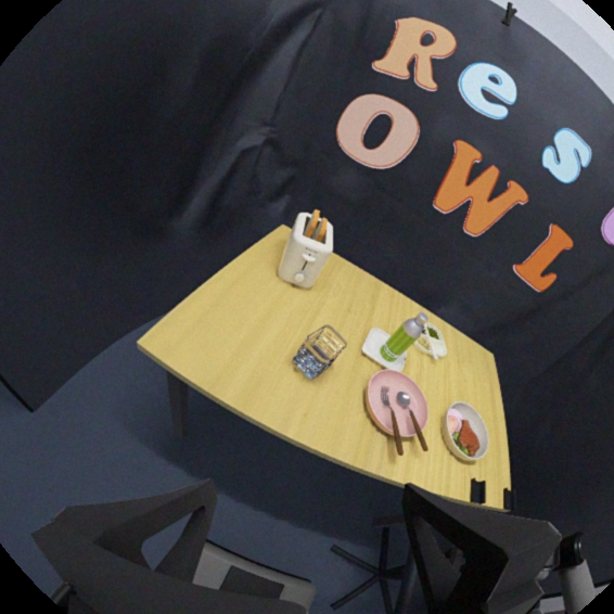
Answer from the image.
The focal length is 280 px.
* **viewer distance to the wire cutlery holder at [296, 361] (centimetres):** 66.5
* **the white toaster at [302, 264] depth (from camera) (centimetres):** 81.2
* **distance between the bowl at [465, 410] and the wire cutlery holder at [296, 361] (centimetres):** 58.0
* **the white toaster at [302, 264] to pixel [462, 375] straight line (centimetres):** 70.8
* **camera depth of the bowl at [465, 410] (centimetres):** 74.7
